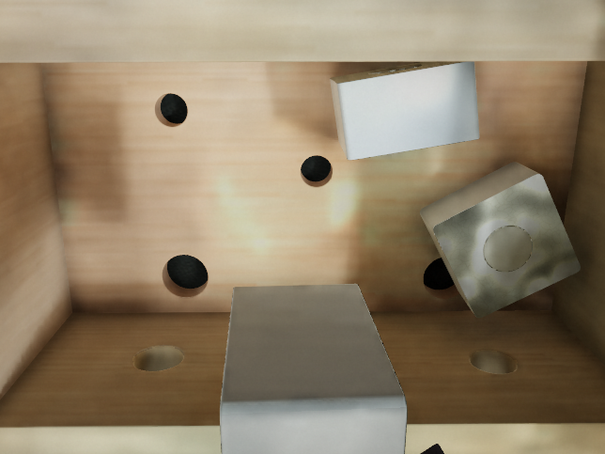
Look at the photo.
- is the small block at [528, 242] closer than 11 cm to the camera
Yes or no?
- No
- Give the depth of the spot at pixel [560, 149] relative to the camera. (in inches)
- 7.9 in
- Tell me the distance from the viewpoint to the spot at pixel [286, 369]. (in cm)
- 7.2 cm
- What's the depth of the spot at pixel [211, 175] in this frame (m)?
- 0.202 m
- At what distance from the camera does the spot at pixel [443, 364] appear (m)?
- 0.180 m
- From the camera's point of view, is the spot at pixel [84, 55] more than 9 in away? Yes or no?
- No
